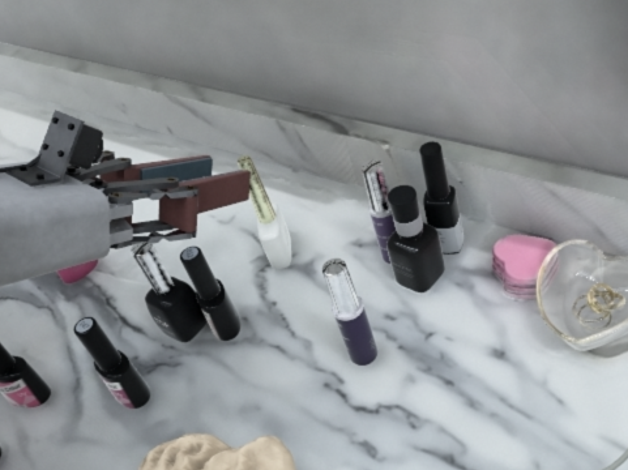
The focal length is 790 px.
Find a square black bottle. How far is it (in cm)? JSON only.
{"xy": [413, 257], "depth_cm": 53.6}
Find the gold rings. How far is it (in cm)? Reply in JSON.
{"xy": [611, 306], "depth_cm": 49.9}
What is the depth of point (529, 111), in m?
0.53
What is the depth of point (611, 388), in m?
0.47
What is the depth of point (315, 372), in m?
0.53
